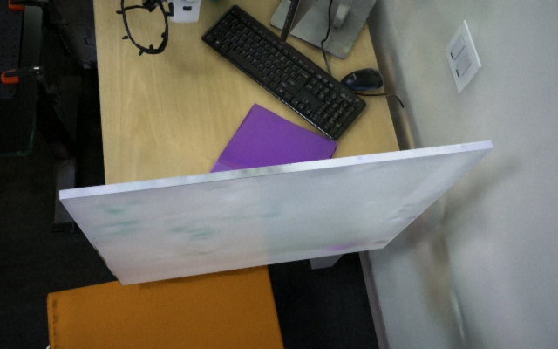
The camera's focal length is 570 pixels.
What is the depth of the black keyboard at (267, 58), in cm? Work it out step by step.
Actual size ≈ 44.9 cm
Opposite edges: (217, 20), (352, 123)
Size in the image = √((352 - 217)² + (123 - 20)²) = 170 px
Distance from the camera = focal length · actual size / size in the image = 570 · 44.9 / 170 = 150.5 cm
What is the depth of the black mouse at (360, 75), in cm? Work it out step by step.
Actual size ≈ 5.6 cm
Opposite edges: (360, 68), (362, 90)
Size in the image = √((362 - 360)² + (90 - 68)²) = 22 px
Distance from the camera = focal length · actual size / size in the image = 570 · 5.6 / 22 = 145.1 cm
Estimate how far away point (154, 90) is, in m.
1.429
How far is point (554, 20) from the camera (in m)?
0.922
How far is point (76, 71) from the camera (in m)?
2.257
